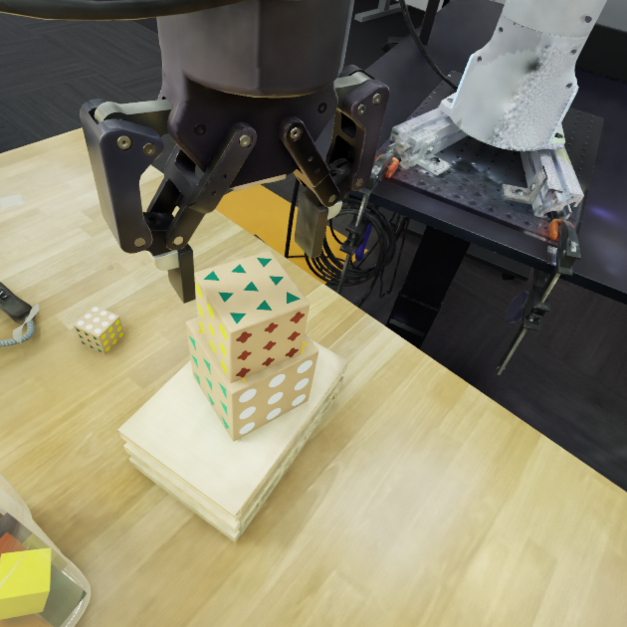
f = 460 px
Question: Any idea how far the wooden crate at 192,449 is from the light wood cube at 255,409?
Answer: 5.7 centimeters

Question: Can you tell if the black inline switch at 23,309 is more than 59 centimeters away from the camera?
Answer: No

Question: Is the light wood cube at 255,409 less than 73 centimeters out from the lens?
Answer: Yes

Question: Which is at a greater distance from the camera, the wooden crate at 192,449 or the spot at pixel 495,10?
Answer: The spot at pixel 495,10

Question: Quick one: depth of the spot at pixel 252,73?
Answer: 16.2 centimeters

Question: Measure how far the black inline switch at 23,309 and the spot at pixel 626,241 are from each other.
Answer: 74.9 centimeters

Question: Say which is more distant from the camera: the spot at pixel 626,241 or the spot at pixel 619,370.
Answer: The spot at pixel 619,370

